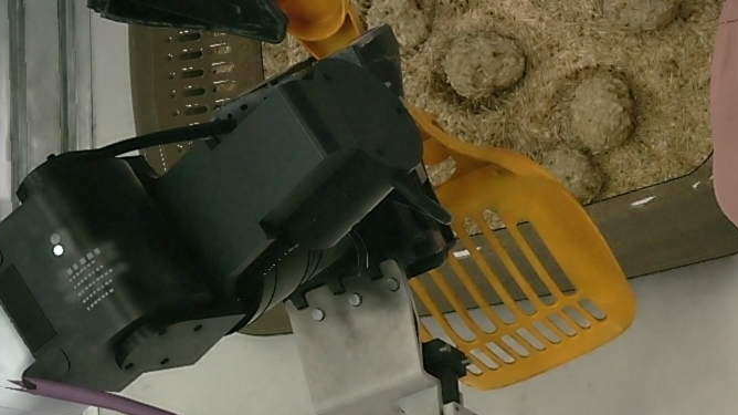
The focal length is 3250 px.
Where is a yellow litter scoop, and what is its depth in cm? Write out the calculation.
Pixel: (582, 261)
Opposite edges: (431, 114), (560, 365)
Size in pixels = sqrt((560 - 431)^2 + (365 - 114)^2) = 282 px
Physical size: about 13.5 cm
Distance from the camera = focal length * physical size / size in pixels = 3250 * 13.5 / 282 = 155.6 cm
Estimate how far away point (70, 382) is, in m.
1.256
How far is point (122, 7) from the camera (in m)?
1.427
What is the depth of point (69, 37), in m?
1.831
